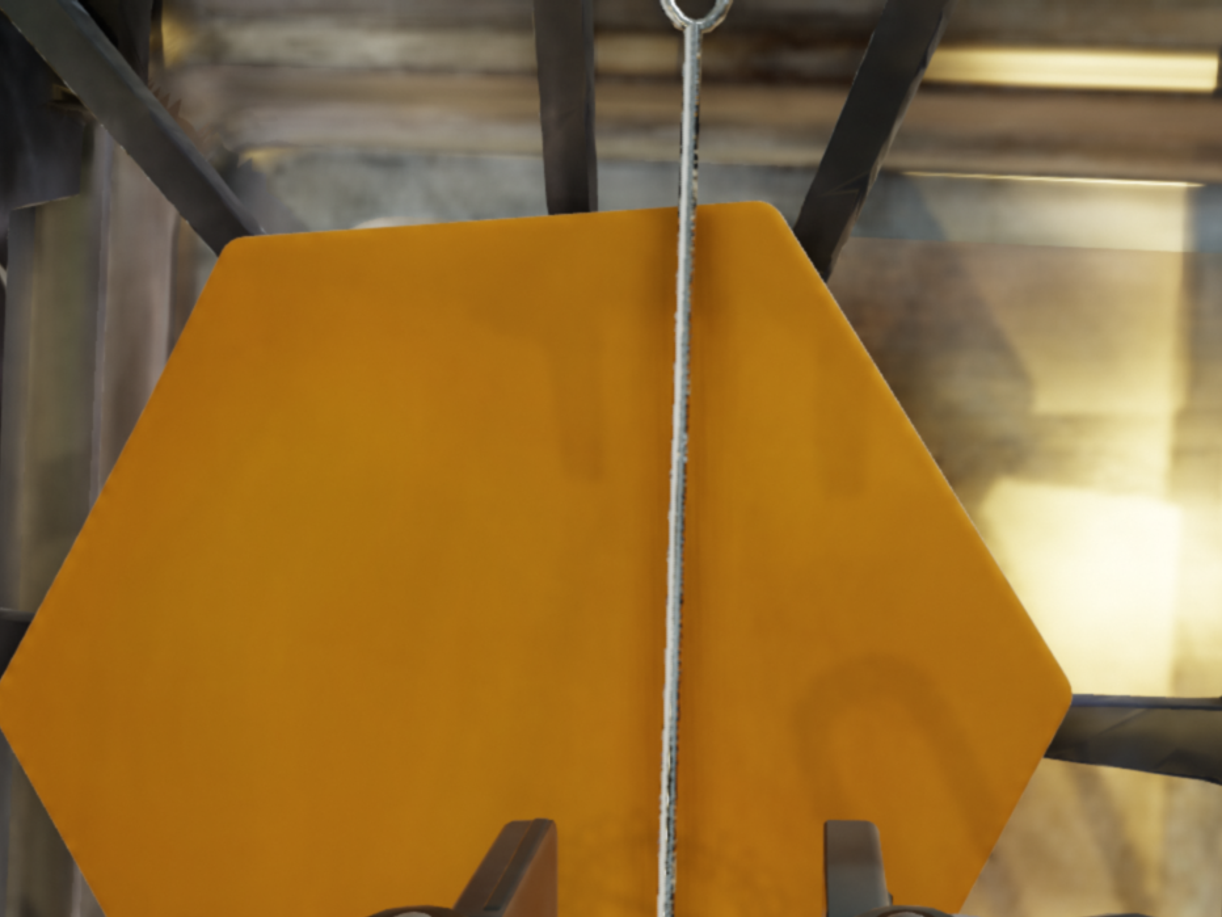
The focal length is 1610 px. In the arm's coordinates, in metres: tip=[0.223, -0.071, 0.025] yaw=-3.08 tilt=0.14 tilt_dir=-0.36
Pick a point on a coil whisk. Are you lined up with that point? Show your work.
Coil whisk: at (669, 713)
Where the gripper would land: (783, 761)
Error right in the picture ≈ -0.016 m
Error up in the picture ≈ 0.011 m
Picture right, in the arm's axes = (cos(yaw), sin(yaw)) = (cos(-3.08), sin(-3.08)) = (-0.998, -0.062)
Picture up, in the arm's axes = (-sin(yaw), cos(yaw)) = (0.062, -0.998)
Move = error right × picture right + error up × picture up = -0.016 × (-0.998, -0.062) + 0.011 × (0.062, -0.998) = (0.017, -0.010) m
Goal = tip + move = (0.223, -0.071) + (0.017, -0.010) = (0.240, -0.081) m
Distance to move = √(0.017² + (-0.010)²) = 0.01972 m
Lined up (within 0.02 m)? 0.01972 < 0.02, so yes
